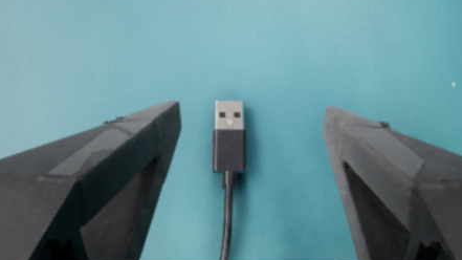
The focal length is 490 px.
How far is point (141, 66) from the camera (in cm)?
21.8
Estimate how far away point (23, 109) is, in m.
0.209
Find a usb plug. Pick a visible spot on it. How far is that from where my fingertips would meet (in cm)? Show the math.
Where the fingertips would meet: pixel (253, 114), depth ≈ 16.3 cm
Usb plug: pixel (236, 152), depth ≈ 20.3 cm
Ahead = object depth - fingertip depth = 20.3 - 16.3 = 4.0 cm
Right of the fingertips ≈ -1.0 cm
Down from the fingertips ≈ 1.6 cm
Total distance = √(ahead² + right² + down²) = √(4.0² + (-1.0)² + 1.6²) = 4.4 cm
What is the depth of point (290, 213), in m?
0.205
